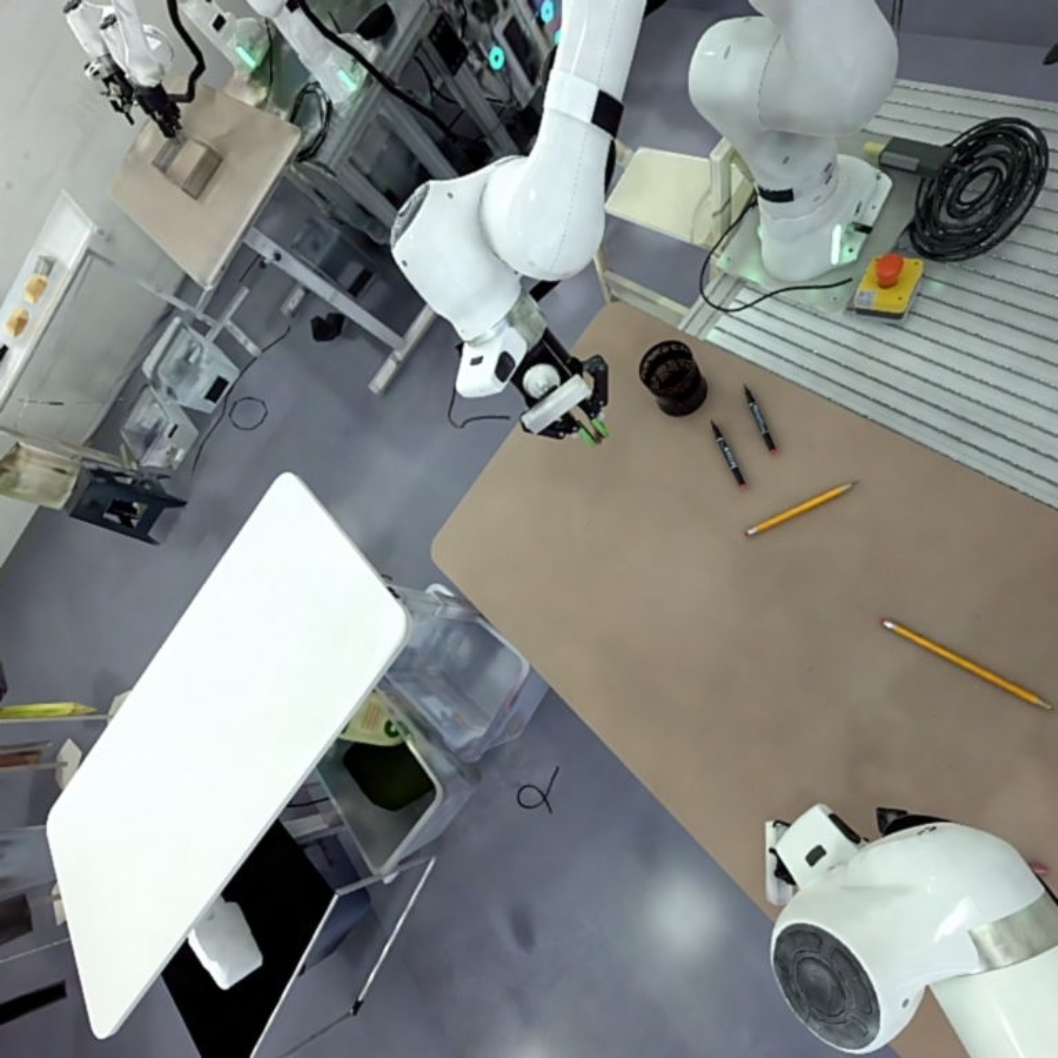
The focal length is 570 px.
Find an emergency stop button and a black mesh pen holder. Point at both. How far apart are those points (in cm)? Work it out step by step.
Emergency stop button: pixel (891, 276), depth: about 85.3 cm
Black mesh pen holder: pixel (695, 394), depth: about 88.2 cm
Offset in the image plane: about 33.3 cm
Depth offset = 88.2 - 85.3 = 2.9 cm
Total distance = sqrt(offset in the image plane^2 + depth offset^2) = sqrt(33.3^2 + 2.9^2) = 33.4 cm
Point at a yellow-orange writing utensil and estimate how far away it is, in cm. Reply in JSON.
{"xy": [982, 672], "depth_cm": 66.2}
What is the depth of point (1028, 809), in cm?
62.2
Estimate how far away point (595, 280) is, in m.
2.19
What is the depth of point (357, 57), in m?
1.80
